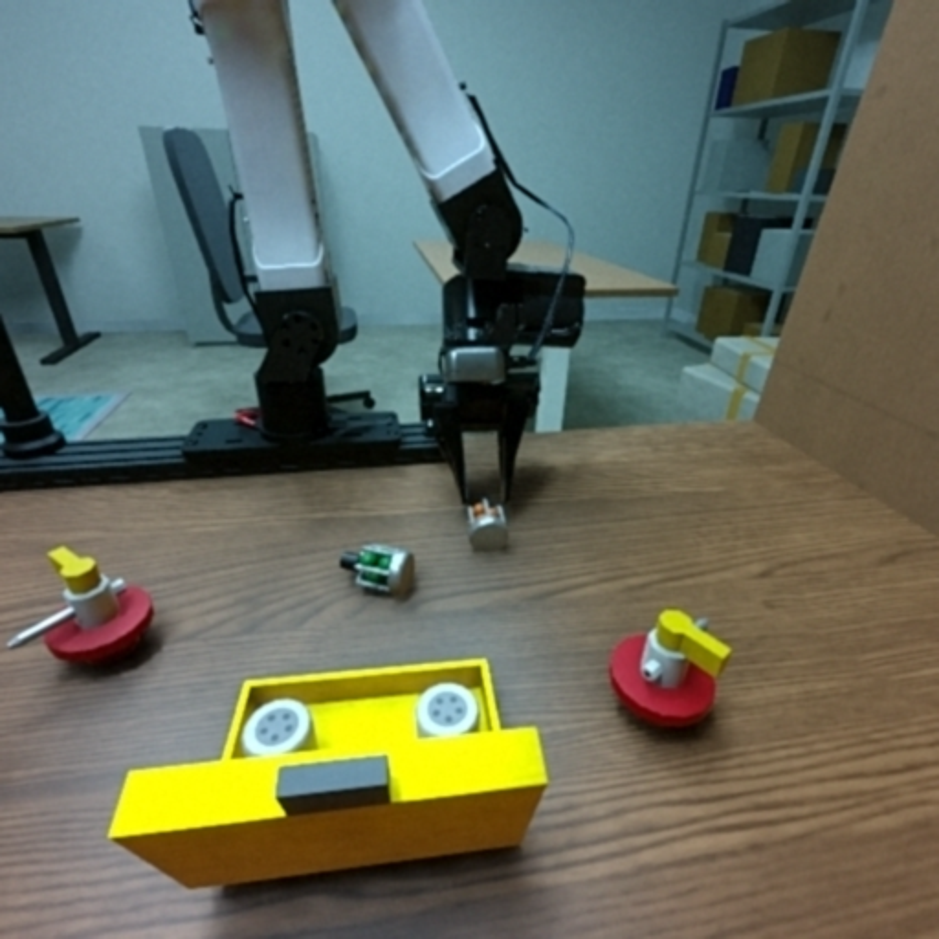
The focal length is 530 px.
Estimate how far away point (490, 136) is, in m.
0.44
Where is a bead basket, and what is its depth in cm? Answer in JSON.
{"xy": [483, 534], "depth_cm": 39.0}
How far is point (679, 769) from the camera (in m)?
0.26
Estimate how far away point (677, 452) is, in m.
0.56
